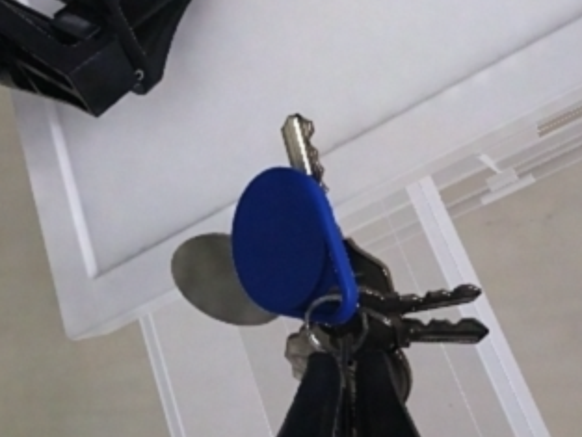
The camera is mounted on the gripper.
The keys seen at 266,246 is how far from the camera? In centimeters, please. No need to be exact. The depth is 12 cm.
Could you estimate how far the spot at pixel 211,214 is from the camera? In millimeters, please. It's about 211 mm away.
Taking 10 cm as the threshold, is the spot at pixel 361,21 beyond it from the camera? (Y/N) Y.
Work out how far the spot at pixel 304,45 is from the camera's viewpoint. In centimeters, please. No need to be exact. 20 cm, roughly.
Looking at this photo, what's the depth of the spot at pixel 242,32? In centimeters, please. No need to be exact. About 21 cm from the camera.
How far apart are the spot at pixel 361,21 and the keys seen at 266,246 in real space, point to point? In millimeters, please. It comes to 103 mm.
